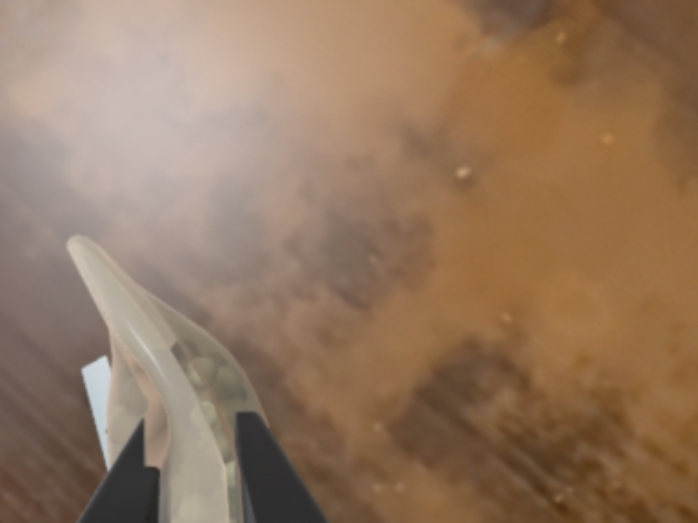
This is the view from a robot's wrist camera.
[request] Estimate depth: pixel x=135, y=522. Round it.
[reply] 8 cm
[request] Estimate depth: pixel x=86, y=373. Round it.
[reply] 23 cm
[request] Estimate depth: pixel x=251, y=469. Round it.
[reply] 9 cm
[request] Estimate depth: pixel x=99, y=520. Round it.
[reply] 8 cm
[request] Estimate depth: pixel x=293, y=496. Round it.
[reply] 8 cm
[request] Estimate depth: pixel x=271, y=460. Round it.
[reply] 9 cm
